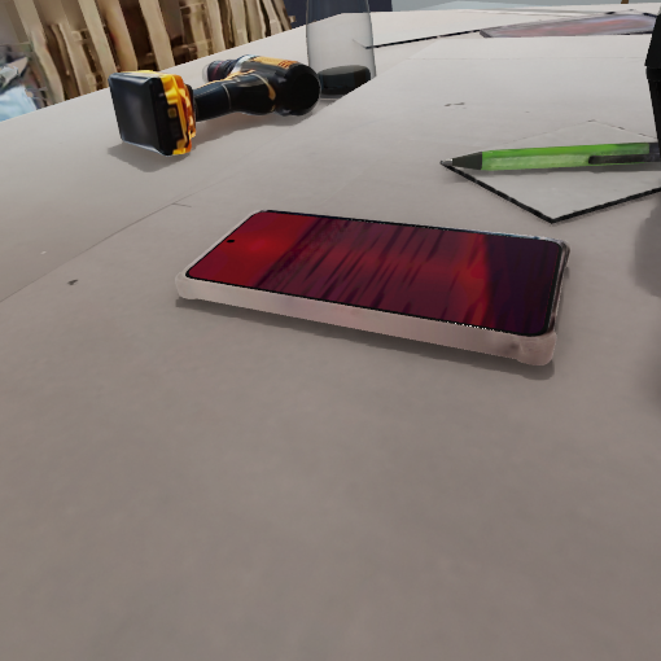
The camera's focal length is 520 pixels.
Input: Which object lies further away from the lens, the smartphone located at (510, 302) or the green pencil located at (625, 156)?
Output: The green pencil.
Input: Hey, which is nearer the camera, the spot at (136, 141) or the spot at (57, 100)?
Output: The spot at (136, 141).
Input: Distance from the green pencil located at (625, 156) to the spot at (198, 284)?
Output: ~259 mm.
